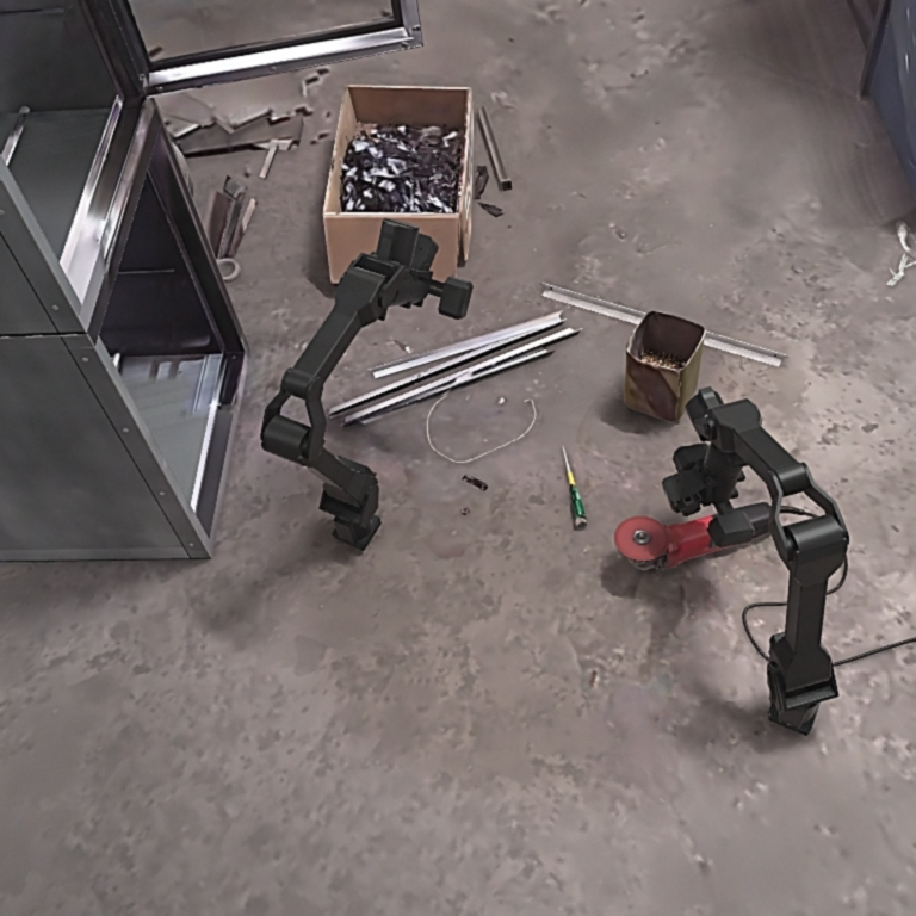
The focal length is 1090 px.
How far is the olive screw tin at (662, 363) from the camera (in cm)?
194.5
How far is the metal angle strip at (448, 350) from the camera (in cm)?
214.1
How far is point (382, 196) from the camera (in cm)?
222.2
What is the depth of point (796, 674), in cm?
153.5
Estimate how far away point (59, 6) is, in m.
1.519
